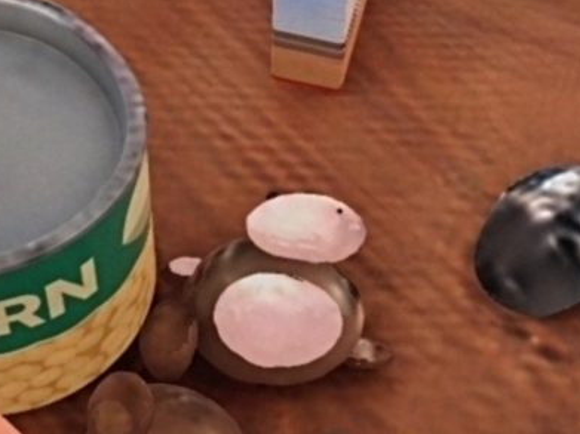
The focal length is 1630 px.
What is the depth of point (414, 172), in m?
0.367
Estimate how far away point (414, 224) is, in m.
0.360
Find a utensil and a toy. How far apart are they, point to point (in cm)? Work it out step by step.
Utensil: at (533, 237), depth ~ 34.7 cm
Toy: at (304, 325), depth ~ 30.6 cm
Offset in the image plane ~ 5.0 cm
Depth offset = 34.7 - 30.6 = 4.1 cm
Distance = sqrt(offset in the image plane**2 + depth offset**2) = sqrt(5.0**2 + 4.1**2) = 6.5 cm
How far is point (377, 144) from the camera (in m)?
0.370
